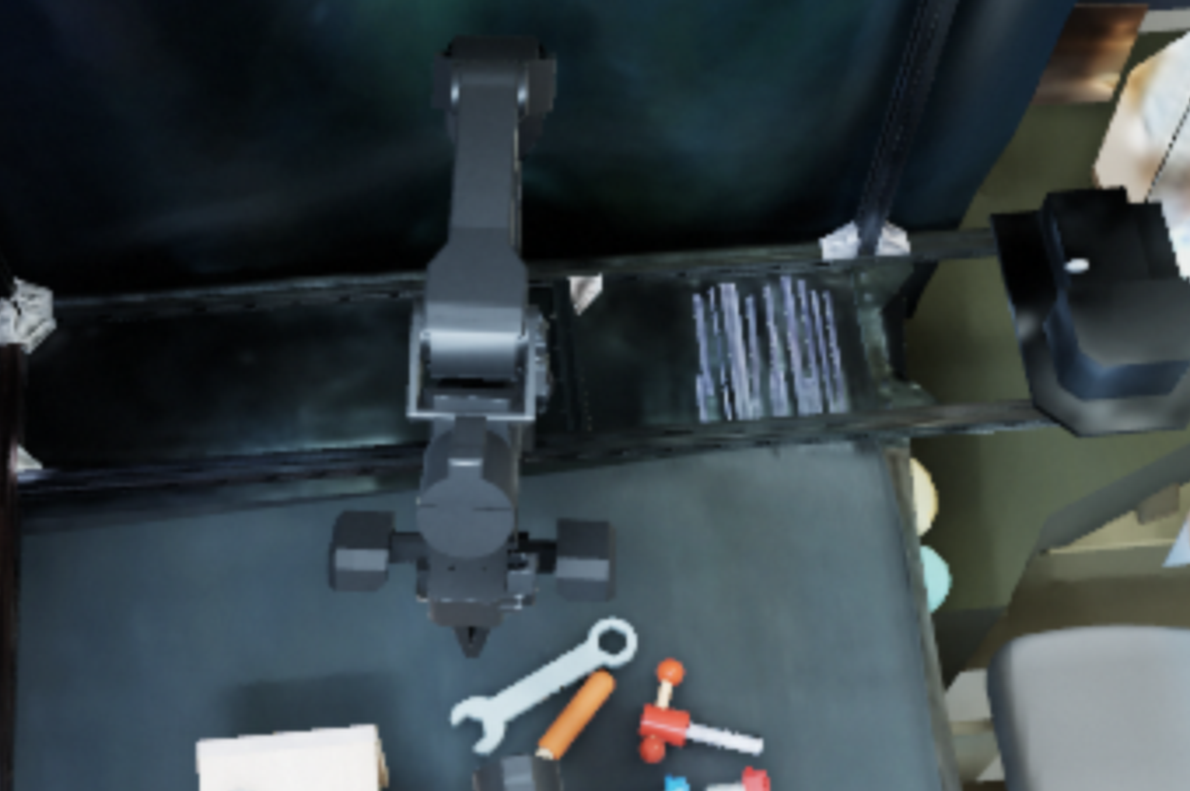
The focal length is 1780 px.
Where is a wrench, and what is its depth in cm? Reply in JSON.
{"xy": [558, 673], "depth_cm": 141.9}
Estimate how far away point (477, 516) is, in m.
1.034
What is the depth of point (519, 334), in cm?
105.7
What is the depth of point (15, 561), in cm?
147.1
